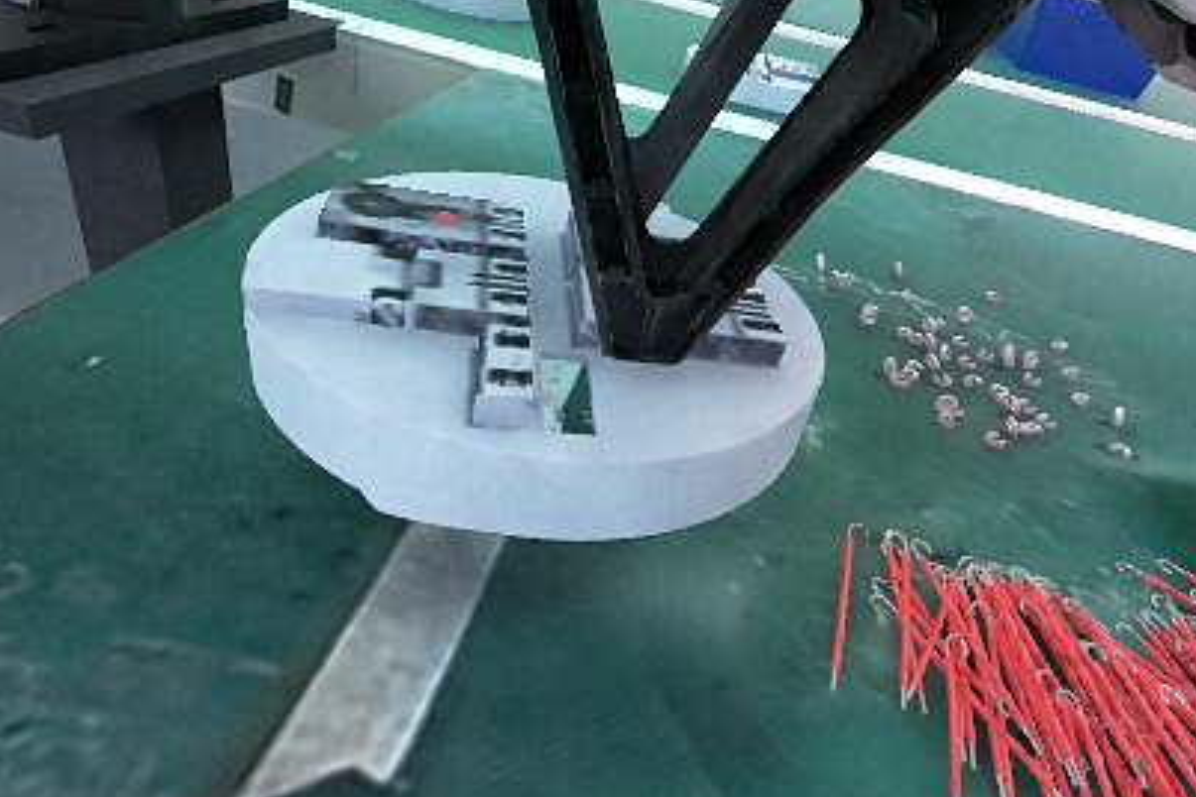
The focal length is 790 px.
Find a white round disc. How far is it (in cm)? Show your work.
Position in the image: (435, 281)
Endpoints: (244, 320), (817, 394)
Size in the image = sqrt((817 - 244)**2 + (394 - 320)**2) = 578 px
Actual size ~ 9.2 cm
Depth = focal length * actual size / size in the image = 790 * 9.2 / 578 = 12.6 cm
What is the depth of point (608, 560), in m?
0.16
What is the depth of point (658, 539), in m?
0.16
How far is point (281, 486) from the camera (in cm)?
15.4
